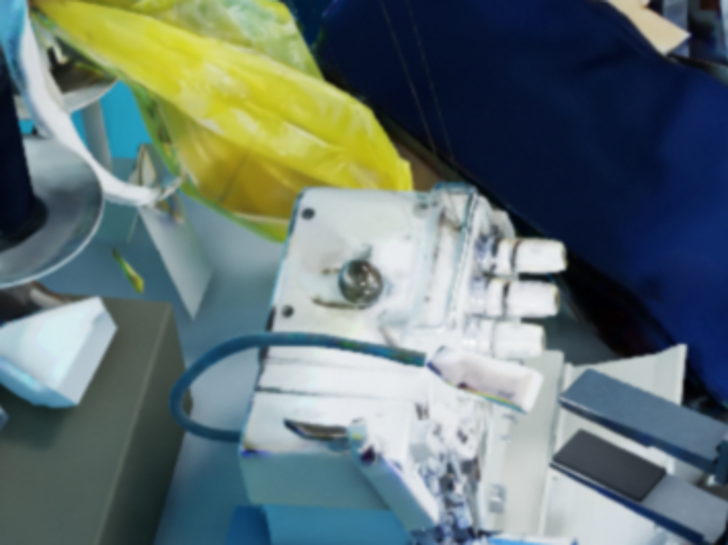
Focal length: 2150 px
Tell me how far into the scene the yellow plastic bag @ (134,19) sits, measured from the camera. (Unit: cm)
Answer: 127 cm
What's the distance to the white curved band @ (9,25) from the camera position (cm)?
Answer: 126 cm
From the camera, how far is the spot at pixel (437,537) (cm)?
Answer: 113 cm
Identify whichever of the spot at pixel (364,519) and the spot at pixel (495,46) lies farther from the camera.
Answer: The spot at pixel (495,46)
